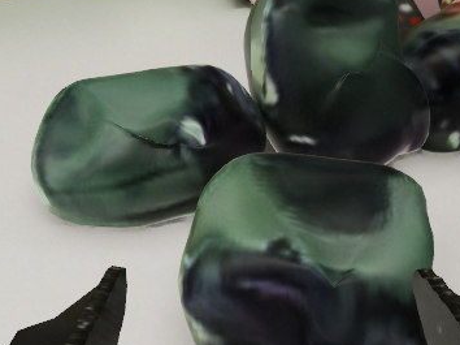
In order to align with point <294, 284>, should the arm translate left or right? right
What vertical offset, in the gripper frame, lies between point <294, 284> and the gripper's approach axis? Report lengths in metres. Count up as positive. -0.099
How far forward must the end effector still travel before its fingertips draw even with point <294, 284>? Report lengths in metres. 0.174
